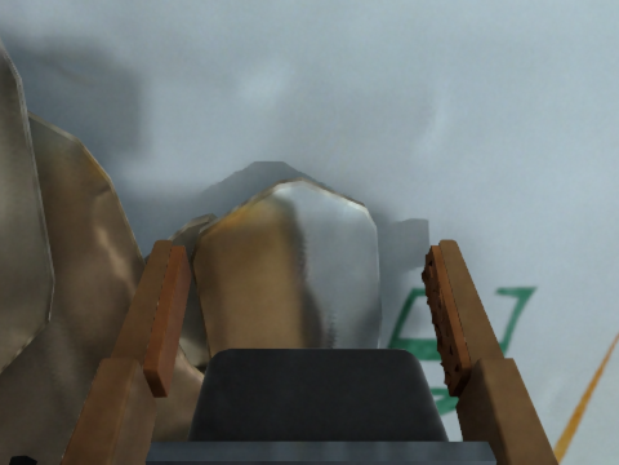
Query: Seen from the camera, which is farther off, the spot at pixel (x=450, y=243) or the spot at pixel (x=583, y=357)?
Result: The spot at pixel (x=583, y=357)
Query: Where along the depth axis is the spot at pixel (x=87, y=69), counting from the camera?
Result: 123 mm
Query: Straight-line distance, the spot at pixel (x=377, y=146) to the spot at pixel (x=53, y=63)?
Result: 82 mm
